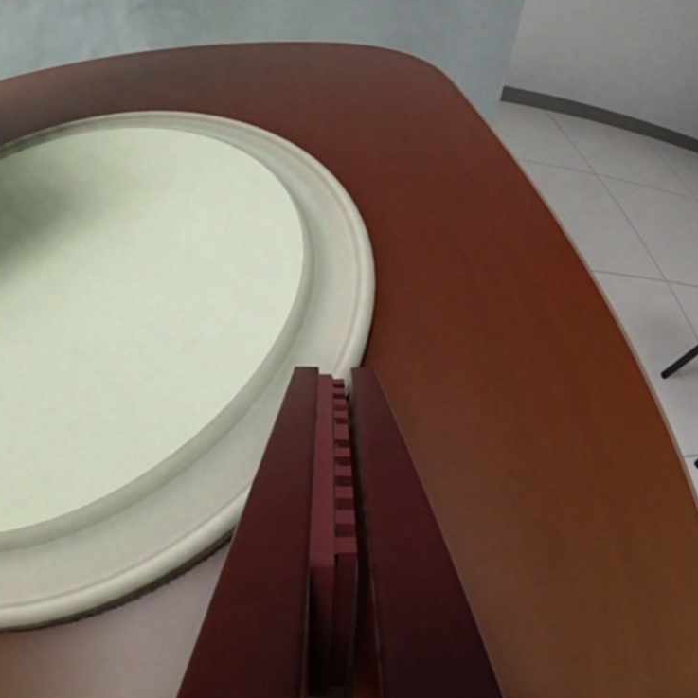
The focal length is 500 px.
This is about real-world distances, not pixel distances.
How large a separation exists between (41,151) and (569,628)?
20.7 cm

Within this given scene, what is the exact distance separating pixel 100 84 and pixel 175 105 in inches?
2.33

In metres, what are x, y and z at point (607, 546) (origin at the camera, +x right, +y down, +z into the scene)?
(0.052, 0.038, 0.084)

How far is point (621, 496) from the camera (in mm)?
91

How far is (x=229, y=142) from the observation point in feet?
0.507

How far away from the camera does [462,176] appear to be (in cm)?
15.9

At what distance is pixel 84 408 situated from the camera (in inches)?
3.34

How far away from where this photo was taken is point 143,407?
8.7 cm

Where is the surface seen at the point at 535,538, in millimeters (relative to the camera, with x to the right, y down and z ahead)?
(36, 35, 85)

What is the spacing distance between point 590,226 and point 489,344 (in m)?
1.623

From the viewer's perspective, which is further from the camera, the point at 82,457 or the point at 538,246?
the point at 538,246

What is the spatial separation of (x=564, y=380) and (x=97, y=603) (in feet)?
0.350

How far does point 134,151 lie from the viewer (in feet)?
0.472

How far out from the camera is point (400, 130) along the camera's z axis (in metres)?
0.176

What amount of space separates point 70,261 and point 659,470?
150 millimetres

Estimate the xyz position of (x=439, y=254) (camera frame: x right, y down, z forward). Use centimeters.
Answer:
(2.5, -2.6, 13.1)

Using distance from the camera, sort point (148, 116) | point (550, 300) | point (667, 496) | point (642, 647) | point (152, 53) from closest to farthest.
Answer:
point (642, 647), point (667, 496), point (550, 300), point (148, 116), point (152, 53)

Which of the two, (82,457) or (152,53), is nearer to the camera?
(82,457)

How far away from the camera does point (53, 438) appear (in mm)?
80

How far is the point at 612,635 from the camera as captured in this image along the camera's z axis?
73 millimetres

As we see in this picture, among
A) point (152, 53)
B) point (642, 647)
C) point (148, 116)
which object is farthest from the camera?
point (152, 53)

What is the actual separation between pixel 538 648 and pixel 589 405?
0.056 metres

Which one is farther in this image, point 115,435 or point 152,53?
point 152,53
